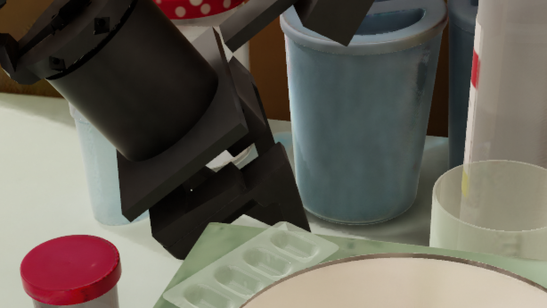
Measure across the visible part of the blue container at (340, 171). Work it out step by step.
Actual span ≈ 7.8 cm
Edges: (291, 130), (427, 127)
Span in the image = sqrt((427 - 291)^2 + (130 - 127)^2) = 136 px
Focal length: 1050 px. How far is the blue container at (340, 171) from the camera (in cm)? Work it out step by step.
Distance from the camera = focal length * actual span / span in the image = 1050 * 7.8 / 136 = 60.2 cm
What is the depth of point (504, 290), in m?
0.287
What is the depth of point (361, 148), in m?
0.586
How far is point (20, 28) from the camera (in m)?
0.810
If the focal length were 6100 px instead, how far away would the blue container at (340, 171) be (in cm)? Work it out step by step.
Distance from the camera = focal length * actual span / span in the image = 6100 * 7.8 / 136 = 349.9 cm
